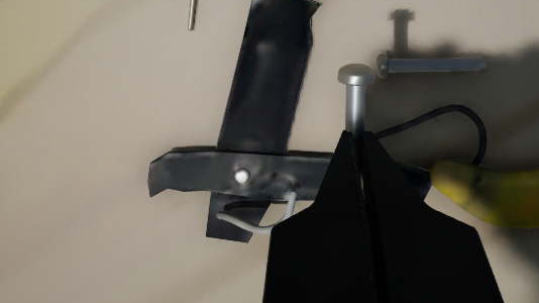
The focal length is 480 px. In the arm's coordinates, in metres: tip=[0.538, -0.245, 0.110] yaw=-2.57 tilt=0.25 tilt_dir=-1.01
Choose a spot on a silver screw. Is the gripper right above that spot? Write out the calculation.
Silver screw: pixel (410, 65)
Spot straight below the gripper: (344, 80)
Error right in the image ≈ 0.018 m
Error up in the image ≈ 0.006 m
Image right, in the arm's axes = (cos(yaw), sin(yaw)) = (cos(-2.57), sin(-2.57)) = (-0.841, -0.541)
Image up, in the arm's axes = (-sin(yaw), cos(yaw)) = (0.541, -0.841)
Move = error right * image right + error up * image up = 0.018 * (-0.841, -0.541) + 0.006 * (0.541, -0.841) = (-0.012, -0.015) m
Goal = tip + move = (0.538, -0.245) + (-0.012, -0.015) = (0.526, -0.260) m
Distance to move = sqrt((-0.012)^2 + (-0.015)^2) = 0.019 m
Lined up (within 0.02 m)? 0.019 < 0.02, so yes
